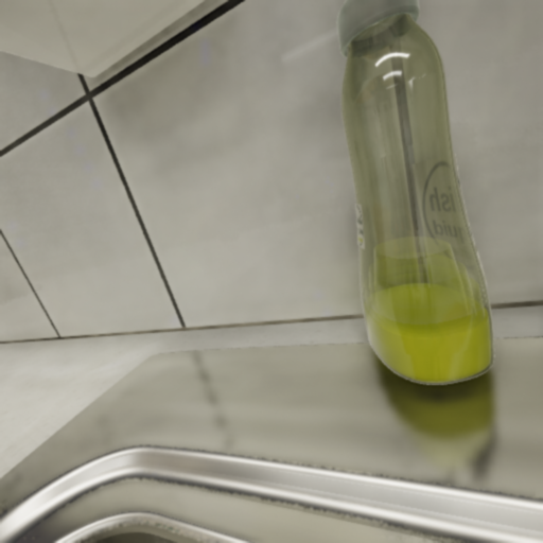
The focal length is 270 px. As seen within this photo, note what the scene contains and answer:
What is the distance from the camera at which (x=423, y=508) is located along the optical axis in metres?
0.079

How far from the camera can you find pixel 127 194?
22.3 centimetres

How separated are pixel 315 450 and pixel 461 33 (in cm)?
19.1

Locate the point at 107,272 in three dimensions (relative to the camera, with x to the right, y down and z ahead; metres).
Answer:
(-0.160, 0.001, 0.263)

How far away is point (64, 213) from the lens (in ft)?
0.837

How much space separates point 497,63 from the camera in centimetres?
12.3

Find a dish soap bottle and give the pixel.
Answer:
(414, 176)

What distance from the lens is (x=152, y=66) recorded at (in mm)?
177

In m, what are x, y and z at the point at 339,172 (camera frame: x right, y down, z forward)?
(0.041, -0.059, 0.161)

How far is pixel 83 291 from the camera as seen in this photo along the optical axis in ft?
0.943

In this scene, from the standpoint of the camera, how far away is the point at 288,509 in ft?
0.299

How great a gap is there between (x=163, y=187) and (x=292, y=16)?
13.4 centimetres

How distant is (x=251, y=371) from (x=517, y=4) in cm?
21.2

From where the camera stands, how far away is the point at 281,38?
148mm

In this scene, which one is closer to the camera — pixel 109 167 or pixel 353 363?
pixel 353 363

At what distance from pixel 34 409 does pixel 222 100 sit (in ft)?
0.819

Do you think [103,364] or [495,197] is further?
[103,364]

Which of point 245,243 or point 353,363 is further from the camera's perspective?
point 245,243
